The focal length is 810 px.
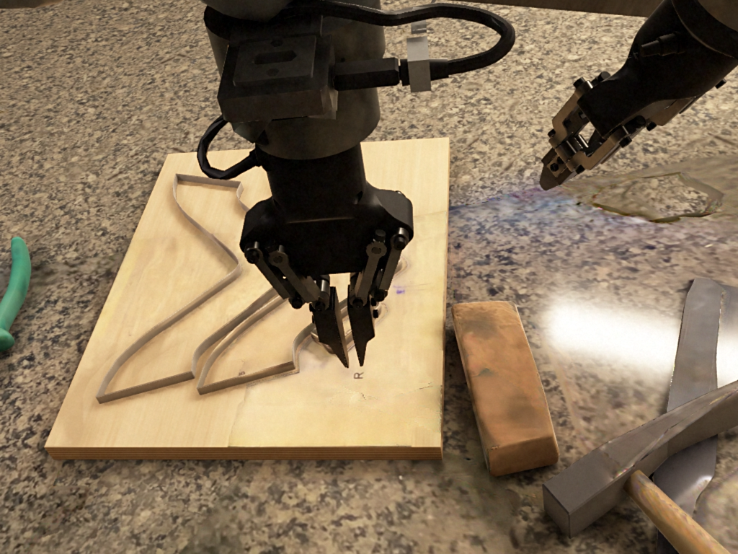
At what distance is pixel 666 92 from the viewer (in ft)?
1.363

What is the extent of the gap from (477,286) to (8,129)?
0.565 m

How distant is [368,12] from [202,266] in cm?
38.7

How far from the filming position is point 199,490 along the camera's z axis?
0.529m

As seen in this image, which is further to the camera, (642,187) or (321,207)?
(642,187)

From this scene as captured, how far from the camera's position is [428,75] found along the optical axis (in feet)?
1.010

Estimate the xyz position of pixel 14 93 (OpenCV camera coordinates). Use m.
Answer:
(-0.408, -0.211, 0.937)

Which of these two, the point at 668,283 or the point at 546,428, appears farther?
the point at 668,283

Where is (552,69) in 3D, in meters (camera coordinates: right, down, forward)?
(0.186, -0.210, 0.823)

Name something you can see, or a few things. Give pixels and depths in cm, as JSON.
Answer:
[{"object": "hammer", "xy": [574, 497], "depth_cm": 45.8}, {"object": "green handled pliers", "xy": [20, 274], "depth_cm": 68.0}, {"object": "flat metal strip", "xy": [700, 339], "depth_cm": 55.6}, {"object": "brown block", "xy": [481, 342], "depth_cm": 54.3}, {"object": "bent metal strip", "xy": [145, 387], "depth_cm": 57.0}]

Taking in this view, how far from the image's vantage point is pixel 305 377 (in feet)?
1.846

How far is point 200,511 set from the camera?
1.698ft

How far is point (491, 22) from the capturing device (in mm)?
314

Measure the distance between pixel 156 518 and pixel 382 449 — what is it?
0.150 m

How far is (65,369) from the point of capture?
2.034 ft

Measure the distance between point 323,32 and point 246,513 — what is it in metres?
0.318

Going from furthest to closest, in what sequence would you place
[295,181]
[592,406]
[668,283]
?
[668,283], [592,406], [295,181]

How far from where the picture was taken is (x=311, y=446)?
52.2 cm
